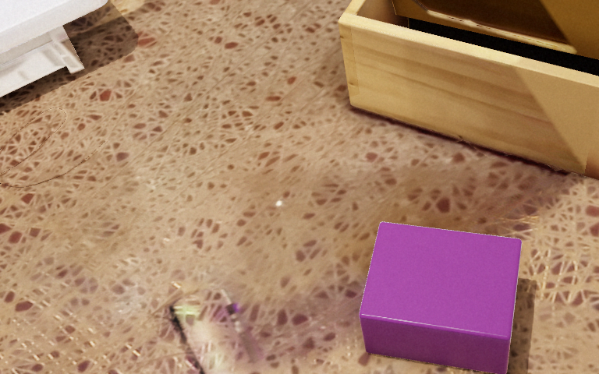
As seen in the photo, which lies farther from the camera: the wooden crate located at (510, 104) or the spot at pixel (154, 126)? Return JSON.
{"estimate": "spot at pixel (154, 126)"}
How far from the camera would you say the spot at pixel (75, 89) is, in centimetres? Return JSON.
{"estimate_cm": 66.6}
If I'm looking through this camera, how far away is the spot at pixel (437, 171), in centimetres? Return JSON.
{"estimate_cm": 57.1}
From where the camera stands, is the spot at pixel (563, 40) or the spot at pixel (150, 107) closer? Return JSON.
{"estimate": "spot at pixel (563, 40)"}
